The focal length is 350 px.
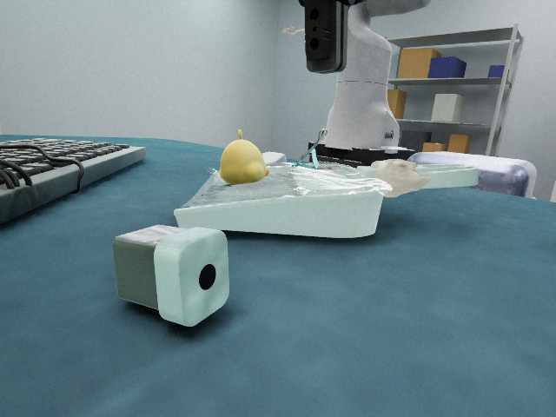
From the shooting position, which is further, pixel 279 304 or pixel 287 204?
pixel 287 204

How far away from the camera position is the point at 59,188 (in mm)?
232

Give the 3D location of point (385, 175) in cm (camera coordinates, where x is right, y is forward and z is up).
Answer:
(7.4, 24.0, 2.3)

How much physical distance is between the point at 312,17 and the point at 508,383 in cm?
20.5

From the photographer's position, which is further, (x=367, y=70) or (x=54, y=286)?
(x=367, y=70)

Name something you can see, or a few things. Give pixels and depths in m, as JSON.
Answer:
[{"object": "teal binder clip", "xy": [313, 147], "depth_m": 0.285}, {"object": "light green dustpan", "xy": [305, 202], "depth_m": 0.189}, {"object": "black keyboard", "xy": [23, 176], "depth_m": 0.195}, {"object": "yellow rubber duck", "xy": [248, 159], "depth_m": 0.238}]

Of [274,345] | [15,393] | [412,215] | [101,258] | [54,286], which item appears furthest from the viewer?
[412,215]

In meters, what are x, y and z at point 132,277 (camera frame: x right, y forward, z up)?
(-0.046, 0.109, -0.022)

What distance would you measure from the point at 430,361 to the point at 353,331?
0.077ft

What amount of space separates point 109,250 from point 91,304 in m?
0.049

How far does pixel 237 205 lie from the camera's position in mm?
184

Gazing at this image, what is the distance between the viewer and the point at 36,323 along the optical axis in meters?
0.103

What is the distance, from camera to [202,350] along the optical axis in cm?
9.7

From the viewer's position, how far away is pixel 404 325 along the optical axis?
0.388 ft

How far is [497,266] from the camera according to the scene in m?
0.181

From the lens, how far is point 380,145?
73.3 cm

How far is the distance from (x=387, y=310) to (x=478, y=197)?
0.325 meters

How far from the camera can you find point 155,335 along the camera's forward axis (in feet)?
0.334
